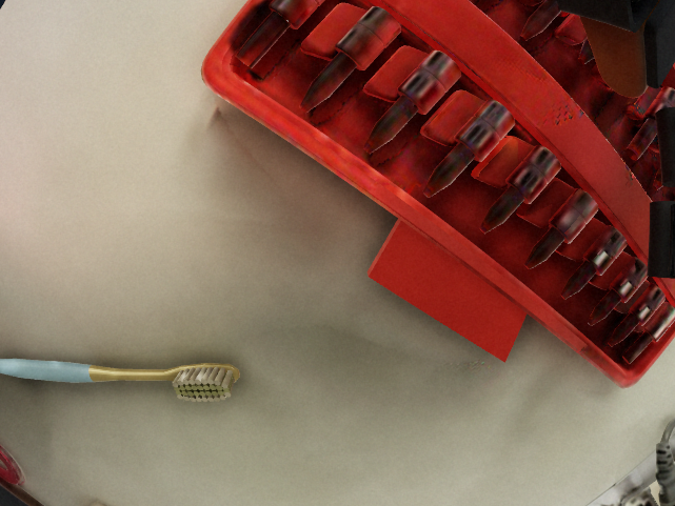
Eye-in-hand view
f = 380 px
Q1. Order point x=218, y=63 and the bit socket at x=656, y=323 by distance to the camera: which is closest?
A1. point x=218, y=63

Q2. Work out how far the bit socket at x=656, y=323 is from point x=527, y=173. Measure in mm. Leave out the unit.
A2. 117

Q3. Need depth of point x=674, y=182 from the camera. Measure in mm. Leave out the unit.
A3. 79

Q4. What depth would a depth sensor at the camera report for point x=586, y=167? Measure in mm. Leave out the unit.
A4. 114

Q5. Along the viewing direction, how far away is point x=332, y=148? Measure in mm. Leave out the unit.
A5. 108

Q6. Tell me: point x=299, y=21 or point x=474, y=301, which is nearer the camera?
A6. point x=299, y=21

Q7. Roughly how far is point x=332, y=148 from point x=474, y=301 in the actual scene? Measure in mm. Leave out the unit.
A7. 72

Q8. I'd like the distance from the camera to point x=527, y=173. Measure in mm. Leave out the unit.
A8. 110

